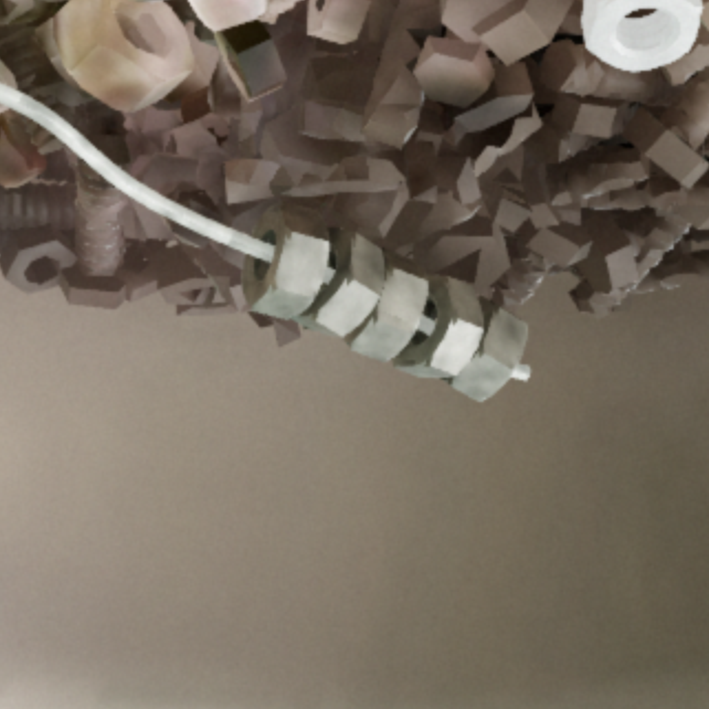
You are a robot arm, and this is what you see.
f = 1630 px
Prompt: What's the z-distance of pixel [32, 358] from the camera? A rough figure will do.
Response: Looks like 11 inches.

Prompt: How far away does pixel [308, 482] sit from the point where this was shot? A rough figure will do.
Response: Around 12 inches.

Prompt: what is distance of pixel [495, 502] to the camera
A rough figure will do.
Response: The depth is 12 inches.

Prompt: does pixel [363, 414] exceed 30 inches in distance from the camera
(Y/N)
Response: N.

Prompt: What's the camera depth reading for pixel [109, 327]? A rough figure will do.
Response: It's 11 inches away.

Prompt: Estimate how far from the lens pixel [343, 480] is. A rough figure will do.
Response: It's about 12 inches away.

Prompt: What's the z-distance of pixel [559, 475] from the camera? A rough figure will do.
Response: Roughly 12 inches from the viewpoint.

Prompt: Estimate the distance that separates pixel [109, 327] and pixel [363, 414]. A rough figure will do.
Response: I get 2 inches.

